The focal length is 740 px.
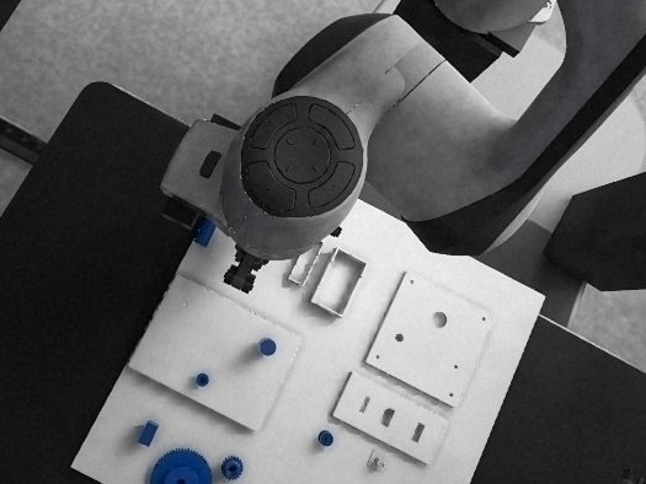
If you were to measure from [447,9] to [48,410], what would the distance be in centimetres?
62.8

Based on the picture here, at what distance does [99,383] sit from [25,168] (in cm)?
100.2

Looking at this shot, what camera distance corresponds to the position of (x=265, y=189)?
1.344 ft

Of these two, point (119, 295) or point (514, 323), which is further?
point (514, 323)

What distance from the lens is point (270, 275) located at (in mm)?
812

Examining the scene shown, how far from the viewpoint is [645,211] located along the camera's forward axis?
3.832ft

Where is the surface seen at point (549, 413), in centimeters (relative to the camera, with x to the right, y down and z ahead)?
(25.2, 18.9, 85.1)

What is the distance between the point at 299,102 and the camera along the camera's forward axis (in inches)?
16.10

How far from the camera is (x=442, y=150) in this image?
0.453 metres

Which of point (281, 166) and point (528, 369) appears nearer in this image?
point (281, 166)

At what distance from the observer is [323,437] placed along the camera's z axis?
792 millimetres

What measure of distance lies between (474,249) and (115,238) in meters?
0.453

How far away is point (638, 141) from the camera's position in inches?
60.36

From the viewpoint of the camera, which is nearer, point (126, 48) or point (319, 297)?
point (319, 297)

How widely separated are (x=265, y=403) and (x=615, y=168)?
3.409ft

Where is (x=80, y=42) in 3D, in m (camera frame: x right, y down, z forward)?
(-0.569, -0.468, 1.672)

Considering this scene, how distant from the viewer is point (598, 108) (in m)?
0.375
